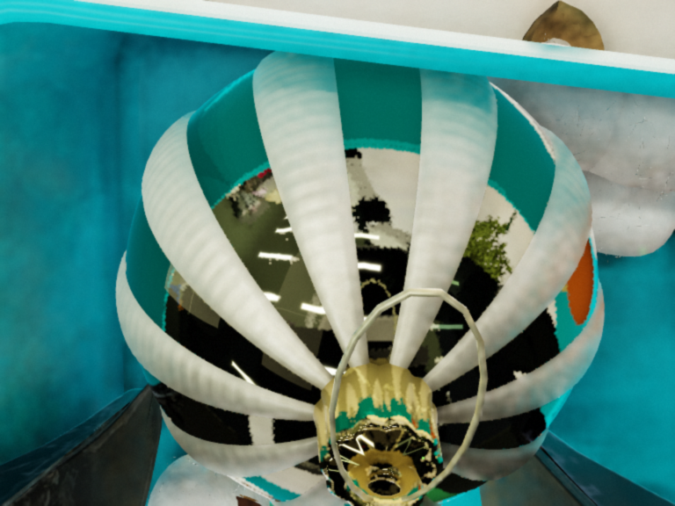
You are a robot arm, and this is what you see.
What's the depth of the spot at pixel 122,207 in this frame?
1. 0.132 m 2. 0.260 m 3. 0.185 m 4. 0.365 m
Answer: 1
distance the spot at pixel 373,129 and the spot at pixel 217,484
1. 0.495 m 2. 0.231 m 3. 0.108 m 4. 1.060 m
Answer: 3
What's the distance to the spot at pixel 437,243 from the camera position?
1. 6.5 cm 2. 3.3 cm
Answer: 1
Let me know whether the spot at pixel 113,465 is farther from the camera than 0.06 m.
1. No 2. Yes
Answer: 2
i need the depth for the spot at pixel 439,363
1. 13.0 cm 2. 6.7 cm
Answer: 2
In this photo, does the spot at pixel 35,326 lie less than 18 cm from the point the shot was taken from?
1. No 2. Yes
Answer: 2
